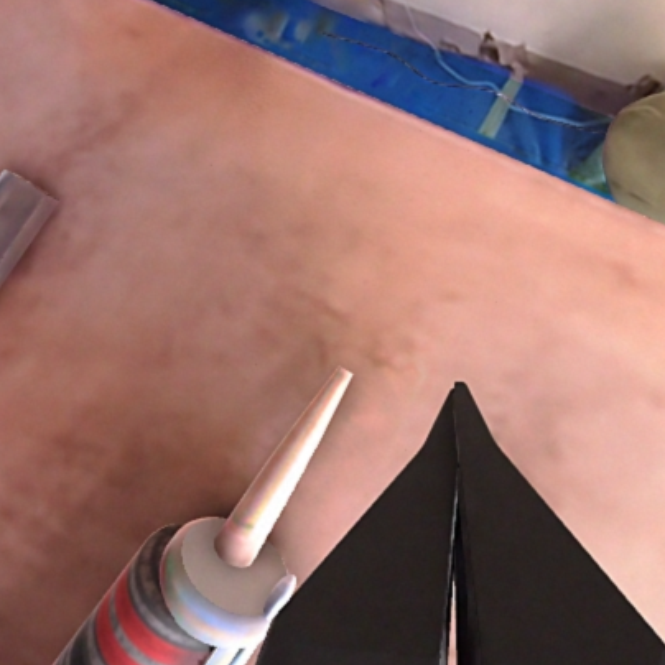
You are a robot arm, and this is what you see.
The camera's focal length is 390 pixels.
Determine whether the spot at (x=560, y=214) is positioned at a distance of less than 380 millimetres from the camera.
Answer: Yep
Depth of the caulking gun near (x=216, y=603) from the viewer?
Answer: 144 millimetres
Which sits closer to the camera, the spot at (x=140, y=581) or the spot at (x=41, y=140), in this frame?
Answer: The spot at (x=140, y=581)
